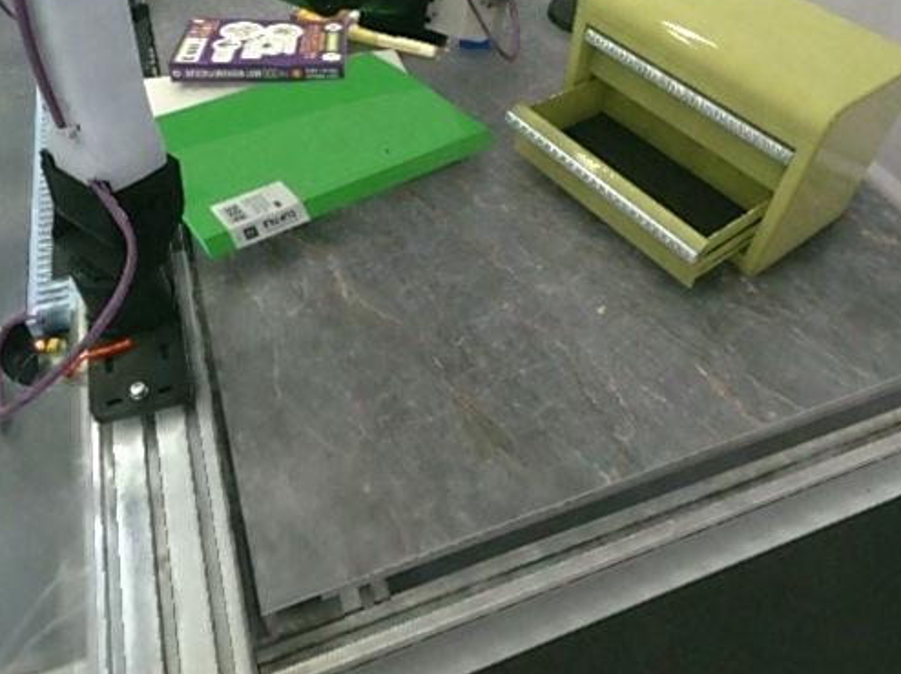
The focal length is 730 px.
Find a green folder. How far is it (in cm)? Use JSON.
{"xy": [243, 155], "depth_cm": 72.2}
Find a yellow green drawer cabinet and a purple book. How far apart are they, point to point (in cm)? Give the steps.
Yellow green drawer cabinet: at (719, 61), depth ≈ 62.2 cm
Purple book: at (232, 62), depth ≈ 82.8 cm
Gap across the image ≈ 48.4 cm
Depth gap = 82.8 - 62.2 = 20.6 cm
Distance = sqrt(gap across the image^2 + depth gap^2) = sqrt(48.4^2 + 20.6^2) = 52.6 cm
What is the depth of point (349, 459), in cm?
53.2
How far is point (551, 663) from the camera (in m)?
1.128
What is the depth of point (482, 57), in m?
0.938
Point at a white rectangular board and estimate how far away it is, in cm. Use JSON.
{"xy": [159, 102], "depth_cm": 81.4}
